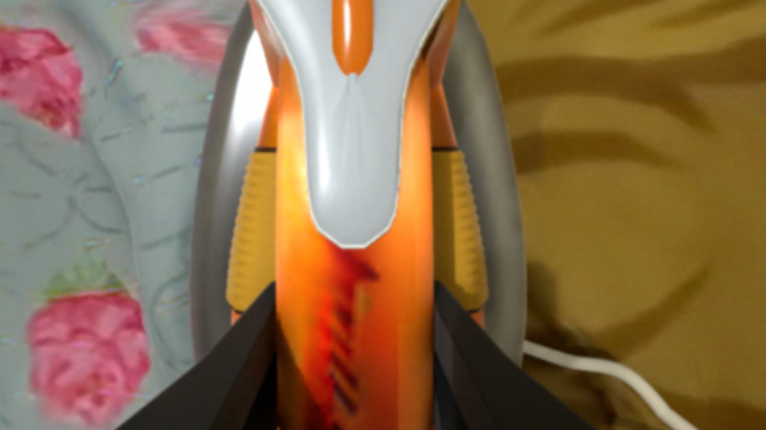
[INFO] forward gripper travel left to the white power cord at x=660, y=408: 4.2 cm
[INFO] the white power cord at x=660, y=408 lateral side relative to the gripper: right
